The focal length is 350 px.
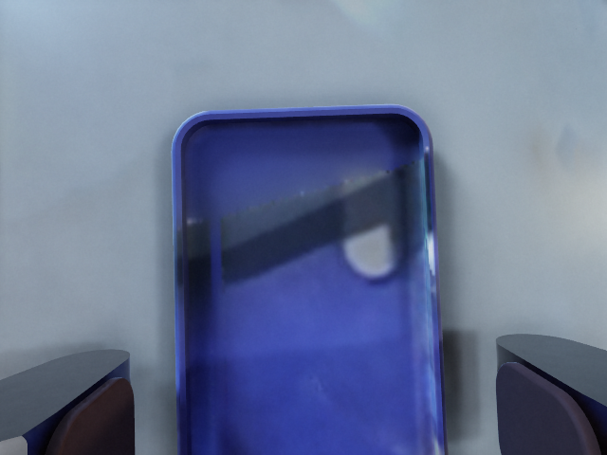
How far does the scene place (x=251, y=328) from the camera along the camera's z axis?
10.9cm

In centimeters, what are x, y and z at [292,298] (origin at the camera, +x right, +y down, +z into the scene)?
(-0.3, 2.2, 10.9)

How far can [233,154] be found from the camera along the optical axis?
111mm

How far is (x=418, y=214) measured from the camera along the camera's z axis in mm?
109

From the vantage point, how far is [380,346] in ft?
0.357

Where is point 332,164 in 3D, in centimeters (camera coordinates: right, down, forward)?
(0.9, -2.0, 11.1)

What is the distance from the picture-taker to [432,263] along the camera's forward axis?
101 millimetres

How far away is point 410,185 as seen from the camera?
0.363ft

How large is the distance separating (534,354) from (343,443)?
0.061 meters

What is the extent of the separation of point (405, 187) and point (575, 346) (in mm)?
60

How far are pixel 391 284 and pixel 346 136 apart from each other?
0.049m

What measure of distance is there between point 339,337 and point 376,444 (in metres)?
0.034

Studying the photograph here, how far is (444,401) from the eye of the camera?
0.101m

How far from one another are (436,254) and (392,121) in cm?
4.4

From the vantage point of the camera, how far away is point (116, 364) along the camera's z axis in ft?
0.282

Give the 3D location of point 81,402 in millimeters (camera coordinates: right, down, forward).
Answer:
(-44, 35, 69)

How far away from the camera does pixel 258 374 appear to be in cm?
10.9

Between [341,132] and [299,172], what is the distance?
0.019 metres
